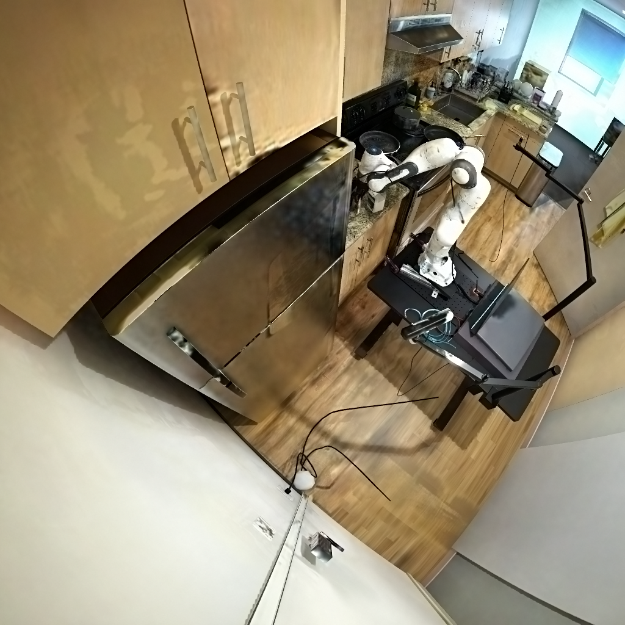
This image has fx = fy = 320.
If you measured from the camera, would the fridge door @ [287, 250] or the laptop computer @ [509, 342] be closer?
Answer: fridge door
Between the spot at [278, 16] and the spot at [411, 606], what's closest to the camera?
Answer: spot at [278, 16]
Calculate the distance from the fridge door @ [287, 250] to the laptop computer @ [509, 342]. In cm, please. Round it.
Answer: 121
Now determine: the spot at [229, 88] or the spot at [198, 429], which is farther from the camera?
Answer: spot at [198, 429]
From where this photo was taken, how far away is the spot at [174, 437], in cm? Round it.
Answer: 90
